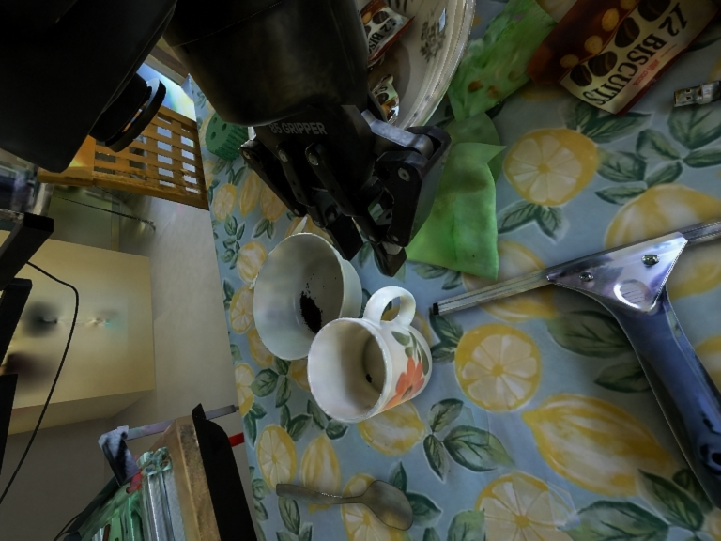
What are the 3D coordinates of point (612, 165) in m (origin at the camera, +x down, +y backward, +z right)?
(-0.088, -0.248, 0.212)

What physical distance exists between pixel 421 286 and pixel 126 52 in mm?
304

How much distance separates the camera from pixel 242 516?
1.658 ft

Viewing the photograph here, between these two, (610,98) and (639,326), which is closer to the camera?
(639,326)

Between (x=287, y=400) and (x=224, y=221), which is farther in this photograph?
(x=224, y=221)

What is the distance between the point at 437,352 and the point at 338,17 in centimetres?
27.7

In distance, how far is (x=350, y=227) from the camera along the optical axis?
0.223 metres

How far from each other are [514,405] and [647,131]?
0.822 ft

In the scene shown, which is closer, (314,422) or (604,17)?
(604,17)

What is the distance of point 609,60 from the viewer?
24.3cm

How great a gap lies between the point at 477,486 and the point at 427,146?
29.0 cm

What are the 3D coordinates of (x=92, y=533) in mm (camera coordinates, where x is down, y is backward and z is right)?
(487, -544, -496)

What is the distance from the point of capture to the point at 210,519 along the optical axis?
464 mm

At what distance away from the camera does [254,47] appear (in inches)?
3.77

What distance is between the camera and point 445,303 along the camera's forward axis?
297 millimetres

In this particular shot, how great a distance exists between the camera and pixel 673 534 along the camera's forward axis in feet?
0.641

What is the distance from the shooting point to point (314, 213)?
19.7 cm

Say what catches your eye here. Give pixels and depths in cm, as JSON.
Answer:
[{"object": "white mug", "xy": [370, 352], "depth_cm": 33.1}, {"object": "metal spoon", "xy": [377, 501], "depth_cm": 30.6}, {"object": "white bowl", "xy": [276, 301], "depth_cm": 39.4}]
